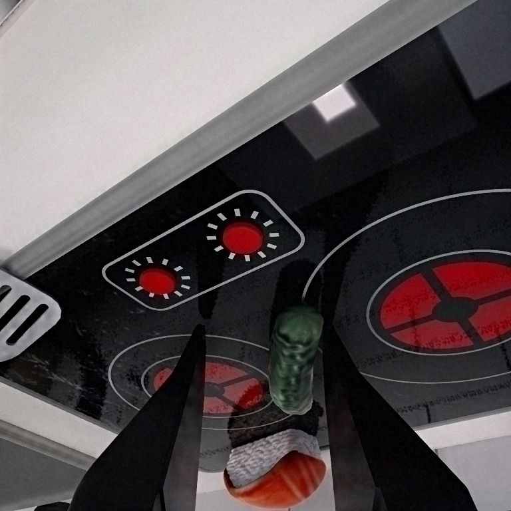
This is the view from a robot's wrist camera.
remaining fingertip advance to point (487, 440):
0.040 m.
remaining fingertip advance to point (451, 374):
0.010 m.
remaining fingertip advance to point (21, 356):
0.019 m.
Gripper-view vertical move to point (21, 356):
Down.
vertical TCP jog to point (451, 374) in wrist frame:
0.026 m down.
